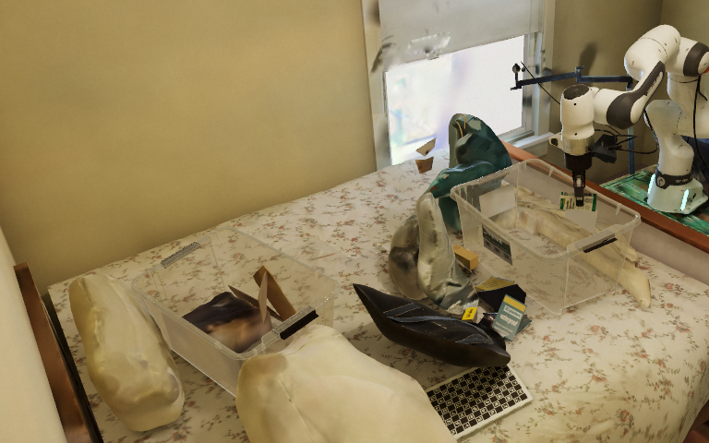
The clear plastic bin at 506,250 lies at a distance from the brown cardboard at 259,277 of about 0.80 metres.
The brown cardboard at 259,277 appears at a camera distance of 2.12 metres.
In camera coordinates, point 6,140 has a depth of 2.44 metres.
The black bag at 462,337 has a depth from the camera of 1.96 metres.
